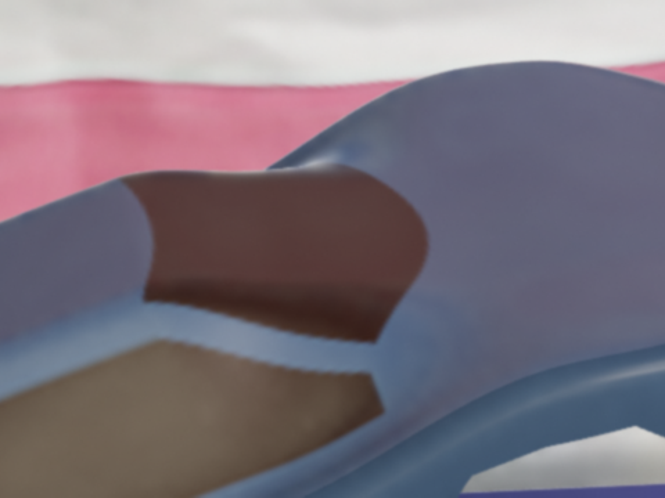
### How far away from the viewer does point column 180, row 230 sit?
21.1 inches

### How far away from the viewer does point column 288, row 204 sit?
21.6 inches

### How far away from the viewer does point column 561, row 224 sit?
21.3 inches

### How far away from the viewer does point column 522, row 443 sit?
19.8 inches

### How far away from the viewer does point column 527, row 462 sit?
33.3 inches

